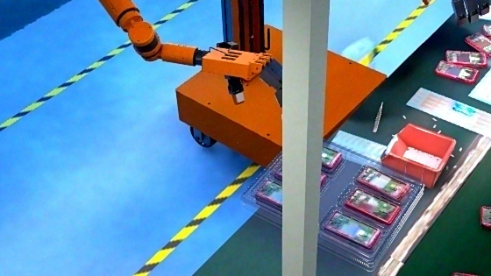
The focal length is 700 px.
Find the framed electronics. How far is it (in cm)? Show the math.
Pixel: (349, 230)
Endpoints: (328, 219), (376, 240)
Size in pixels = √((376 − 328)² + (240 − 219)²) = 52 px
Real size ≈ 12.4 cm
Depth = focal length × real size ÷ size in pixels = 700 × 12.4 ÷ 52 = 166.9 cm
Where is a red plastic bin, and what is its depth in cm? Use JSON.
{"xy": [423, 142], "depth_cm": 187.5}
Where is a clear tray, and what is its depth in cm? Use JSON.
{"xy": [337, 181], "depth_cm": 177.2}
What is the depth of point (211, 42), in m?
3.554
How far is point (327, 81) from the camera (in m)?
2.768
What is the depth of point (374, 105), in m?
2.062
